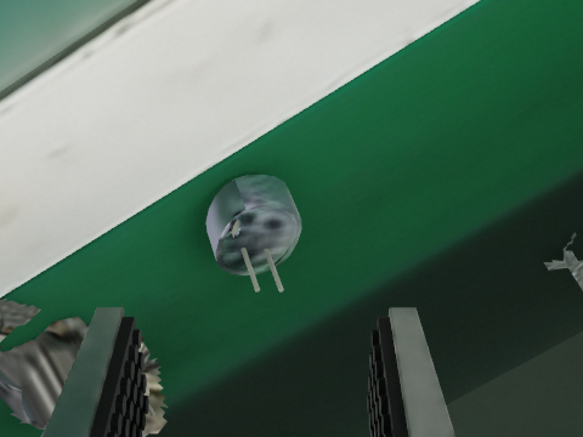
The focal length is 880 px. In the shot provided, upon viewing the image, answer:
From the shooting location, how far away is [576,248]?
308 millimetres

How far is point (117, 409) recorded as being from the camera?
0.423 feet

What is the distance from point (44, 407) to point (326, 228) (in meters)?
0.10

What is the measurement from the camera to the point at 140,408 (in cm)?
14.4

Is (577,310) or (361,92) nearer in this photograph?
(361,92)

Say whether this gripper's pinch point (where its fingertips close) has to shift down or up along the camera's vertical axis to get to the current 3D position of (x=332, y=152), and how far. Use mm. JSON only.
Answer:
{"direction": "up", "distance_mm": 43}

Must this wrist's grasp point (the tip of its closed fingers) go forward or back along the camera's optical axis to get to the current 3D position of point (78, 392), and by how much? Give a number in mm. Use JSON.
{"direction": "back", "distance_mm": 22}

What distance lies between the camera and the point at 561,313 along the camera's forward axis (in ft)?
1.10

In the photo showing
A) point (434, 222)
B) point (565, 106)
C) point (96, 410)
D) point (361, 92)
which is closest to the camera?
point (96, 410)

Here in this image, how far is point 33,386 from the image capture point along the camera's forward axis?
10.06 inches

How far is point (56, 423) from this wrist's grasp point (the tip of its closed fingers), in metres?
0.04

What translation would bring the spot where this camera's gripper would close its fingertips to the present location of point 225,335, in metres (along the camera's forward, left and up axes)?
(0.135, 0.016, -0.013)

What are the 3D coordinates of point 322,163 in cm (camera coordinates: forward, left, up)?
(24.2, -0.9, 1.5)

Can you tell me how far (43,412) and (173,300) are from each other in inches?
1.92

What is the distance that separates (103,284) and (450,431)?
5.95 inches

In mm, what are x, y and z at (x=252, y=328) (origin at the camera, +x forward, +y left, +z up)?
(286, 13, -36)

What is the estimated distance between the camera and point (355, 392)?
33.3cm

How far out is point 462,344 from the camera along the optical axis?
1.086 feet

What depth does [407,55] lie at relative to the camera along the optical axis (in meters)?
0.22

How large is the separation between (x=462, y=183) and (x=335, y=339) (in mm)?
75

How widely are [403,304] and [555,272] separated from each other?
5.9 centimetres

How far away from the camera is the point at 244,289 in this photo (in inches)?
10.66

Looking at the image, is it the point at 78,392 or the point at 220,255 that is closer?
the point at 78,392

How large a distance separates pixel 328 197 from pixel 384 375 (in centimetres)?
12.2

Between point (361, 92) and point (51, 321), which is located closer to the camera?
point (361, 92)

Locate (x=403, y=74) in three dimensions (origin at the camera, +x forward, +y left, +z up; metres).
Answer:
(0.228, -0.029, 0.038)

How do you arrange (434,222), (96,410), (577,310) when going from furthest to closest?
(577,310)
(434,222)
(96,410)
